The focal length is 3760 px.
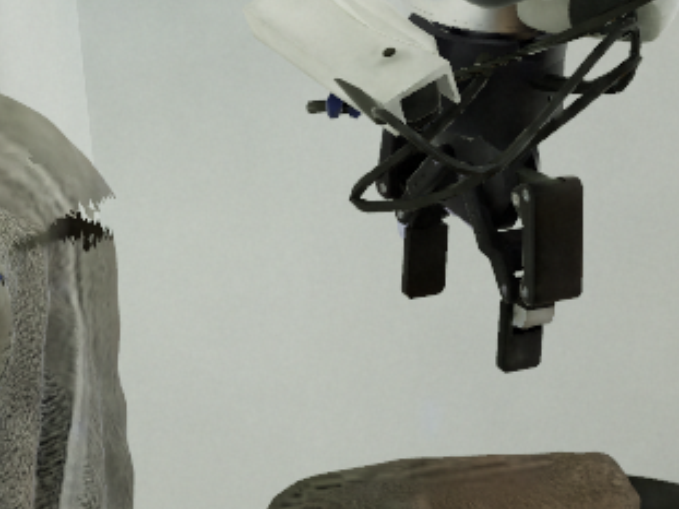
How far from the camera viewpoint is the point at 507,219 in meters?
1.78

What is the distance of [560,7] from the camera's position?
1718 mm

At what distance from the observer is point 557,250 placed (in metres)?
1.74

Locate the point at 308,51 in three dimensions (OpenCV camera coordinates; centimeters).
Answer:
(-1.4, -9.3, 171.6)

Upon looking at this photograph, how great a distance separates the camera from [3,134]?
48.64 inches

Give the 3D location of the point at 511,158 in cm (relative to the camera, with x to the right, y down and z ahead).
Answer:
(7.6, -4.2, 165.5)

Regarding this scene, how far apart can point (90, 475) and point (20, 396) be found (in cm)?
6.0

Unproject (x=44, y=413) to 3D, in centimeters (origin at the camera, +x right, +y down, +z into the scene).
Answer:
(-9.7, 5.3, 124.1)

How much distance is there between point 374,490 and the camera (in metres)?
1.84

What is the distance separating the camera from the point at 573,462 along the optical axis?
190.3cm

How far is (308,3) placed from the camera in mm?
1749

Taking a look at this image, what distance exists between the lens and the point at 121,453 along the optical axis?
1286mm

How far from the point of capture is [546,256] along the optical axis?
174.2cm
